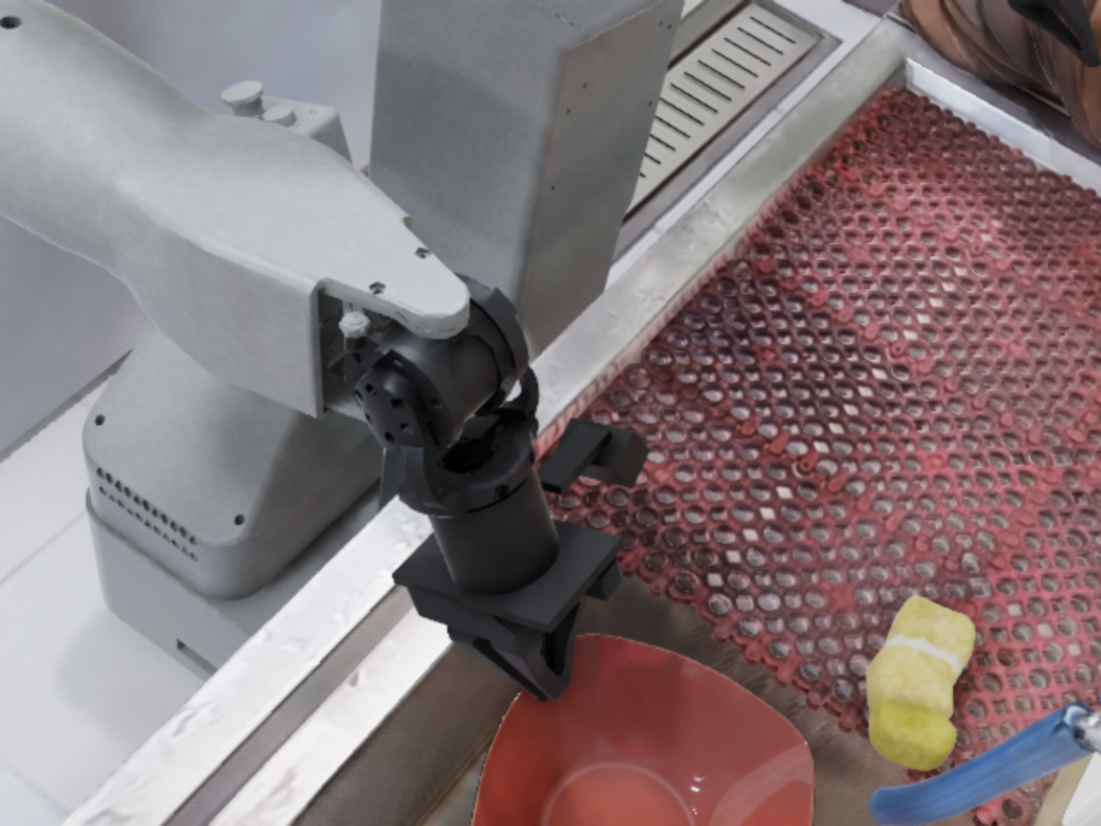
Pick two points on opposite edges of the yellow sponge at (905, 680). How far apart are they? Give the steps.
Actual size ~ 5.2 cm
Endpoints: (865, 673), (953, 689)
Size in pixels = sqrt((953 - 865)**2 + (689 - 673)**2) = 89 px
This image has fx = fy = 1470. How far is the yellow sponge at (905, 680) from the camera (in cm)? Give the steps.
Depth = focal length * actual size / size in pixels = 1470 * 5.2 / 89 = 85.9 cm
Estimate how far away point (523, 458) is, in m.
0.691
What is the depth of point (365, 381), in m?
0.640
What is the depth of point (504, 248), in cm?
113.0
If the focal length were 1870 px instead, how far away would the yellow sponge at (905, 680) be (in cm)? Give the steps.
Depth = focal length * actual size / size in pixels = 1870 * 5.2 / 89 = 109.3 cm
